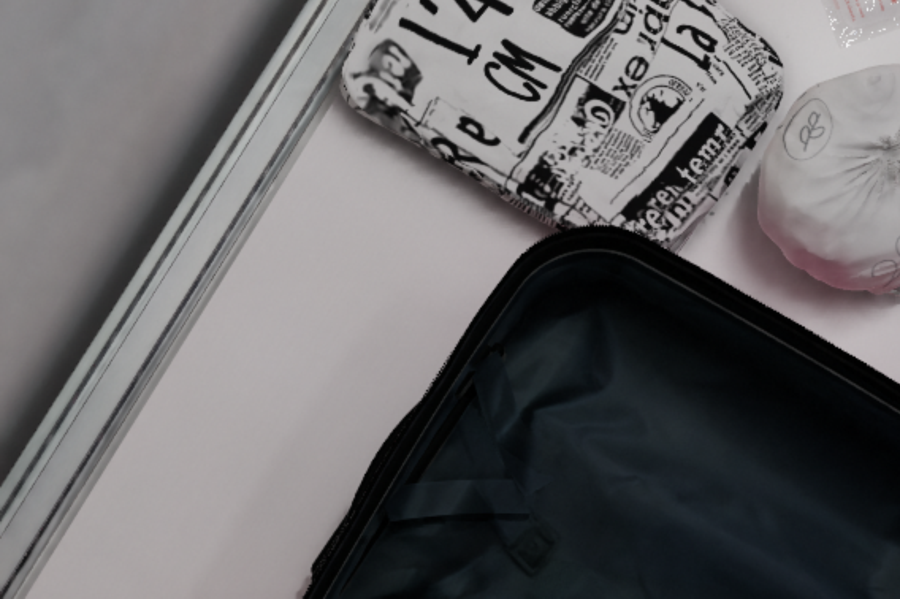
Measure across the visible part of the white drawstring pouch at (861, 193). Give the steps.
Real size: about 15.8 cm
Opposite edges: (847, 289), (881, 65)
Apparent size = sqrt((881 - 847)^2 + (289 - 65)^2) = 227 px
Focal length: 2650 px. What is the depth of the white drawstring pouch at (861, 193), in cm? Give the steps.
Depth = focal length * real size / apparent size = 2650 * 15.8 / 227 = 184.4 cm
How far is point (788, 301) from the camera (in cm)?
187.4
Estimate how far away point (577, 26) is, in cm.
187.8
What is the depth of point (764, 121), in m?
1.881
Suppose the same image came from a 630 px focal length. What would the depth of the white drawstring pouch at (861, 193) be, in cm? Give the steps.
Depth = focal length * real size / apparent size = 630 * 15.8 / 227 = 43.9 cm
